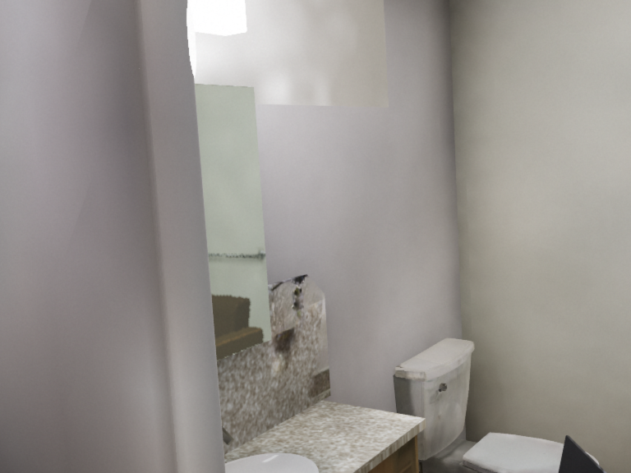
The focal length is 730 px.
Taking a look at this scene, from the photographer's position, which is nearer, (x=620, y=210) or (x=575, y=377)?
(x=620, y=210)

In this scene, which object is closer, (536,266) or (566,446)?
(566,446)

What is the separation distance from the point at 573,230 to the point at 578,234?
0.081 ft

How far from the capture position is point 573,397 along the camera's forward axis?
127.73 inches

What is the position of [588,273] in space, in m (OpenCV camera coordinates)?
(1.184, 0.162, 3.133)

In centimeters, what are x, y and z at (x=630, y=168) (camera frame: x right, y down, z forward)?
(129.9, -27.9, 298.0)

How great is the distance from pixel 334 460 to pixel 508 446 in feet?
4.06

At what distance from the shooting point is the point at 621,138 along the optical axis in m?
2.98

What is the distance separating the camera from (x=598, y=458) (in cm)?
321.5

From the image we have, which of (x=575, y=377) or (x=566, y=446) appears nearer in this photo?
(x=566, y=446)

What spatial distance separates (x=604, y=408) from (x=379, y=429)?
1.43m

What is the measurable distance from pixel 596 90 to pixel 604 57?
0.14 metres

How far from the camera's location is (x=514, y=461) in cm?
284.6

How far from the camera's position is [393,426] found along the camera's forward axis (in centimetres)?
224.3

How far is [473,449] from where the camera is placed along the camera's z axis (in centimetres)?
297.3

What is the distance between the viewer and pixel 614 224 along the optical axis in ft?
9.99

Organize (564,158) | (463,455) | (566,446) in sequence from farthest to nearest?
(564,158) > (463,455) > (566,446)

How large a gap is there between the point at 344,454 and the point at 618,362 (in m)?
1.61

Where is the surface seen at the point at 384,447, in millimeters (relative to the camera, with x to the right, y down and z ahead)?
(198, 609, 2089)

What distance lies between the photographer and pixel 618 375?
3.12 m

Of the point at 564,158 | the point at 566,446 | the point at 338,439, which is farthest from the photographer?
the point at 564,158

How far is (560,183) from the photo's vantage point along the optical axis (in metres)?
3.15

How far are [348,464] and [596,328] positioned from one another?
5.338ft
